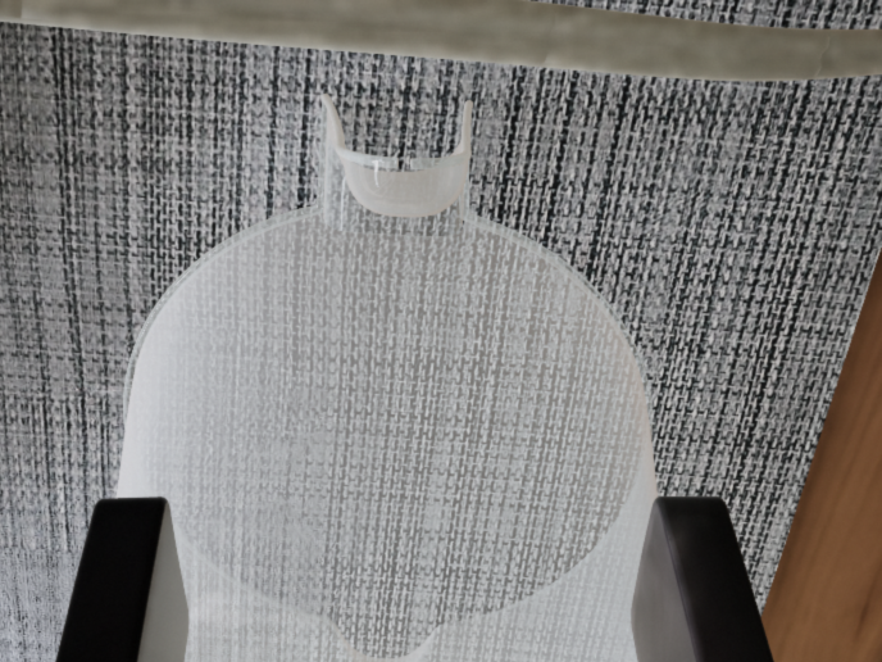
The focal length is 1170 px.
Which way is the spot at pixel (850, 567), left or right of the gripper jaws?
Right, no doubt.
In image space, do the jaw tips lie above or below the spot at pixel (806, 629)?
The jaw tips appear above the spot at pixel (806, 629) in the photo.
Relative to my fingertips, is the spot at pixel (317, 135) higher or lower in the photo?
In the photo, the spot at pixel (317, 135) appears higher than the fingertips.
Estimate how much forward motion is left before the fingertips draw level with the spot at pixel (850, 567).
It's 12.1 cm.
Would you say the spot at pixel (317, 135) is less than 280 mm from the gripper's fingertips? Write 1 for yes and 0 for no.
1
